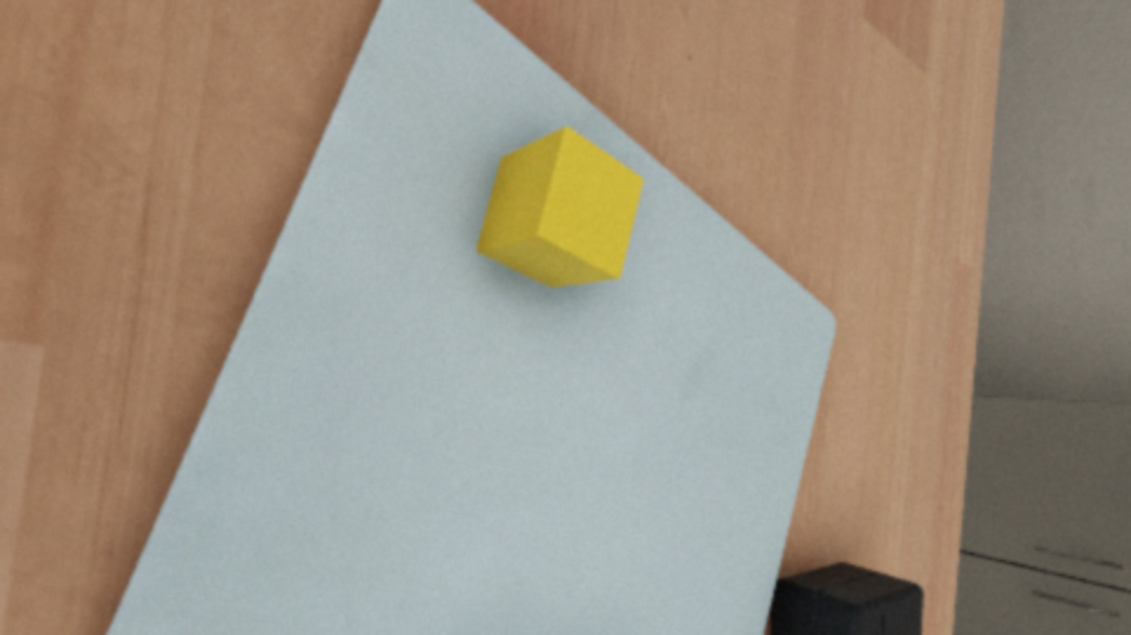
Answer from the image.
the yellow cube grip opening	3.4cm
the yellow cube camera depth	12.1cm
